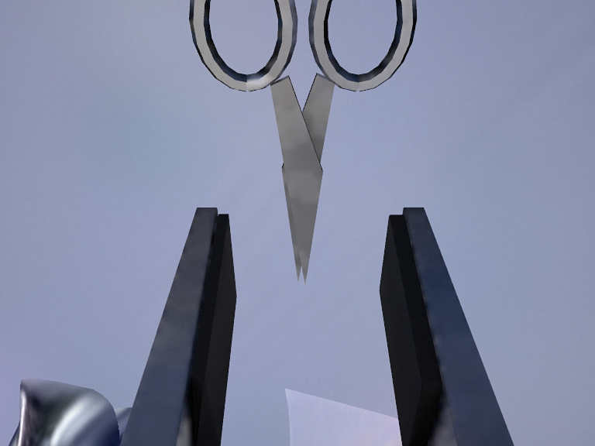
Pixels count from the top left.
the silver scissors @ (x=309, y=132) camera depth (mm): 133
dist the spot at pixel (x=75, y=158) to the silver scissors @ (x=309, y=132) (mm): 57
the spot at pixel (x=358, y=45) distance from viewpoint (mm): 122
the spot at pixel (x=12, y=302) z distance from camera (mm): 175
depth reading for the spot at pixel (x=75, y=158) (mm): 140
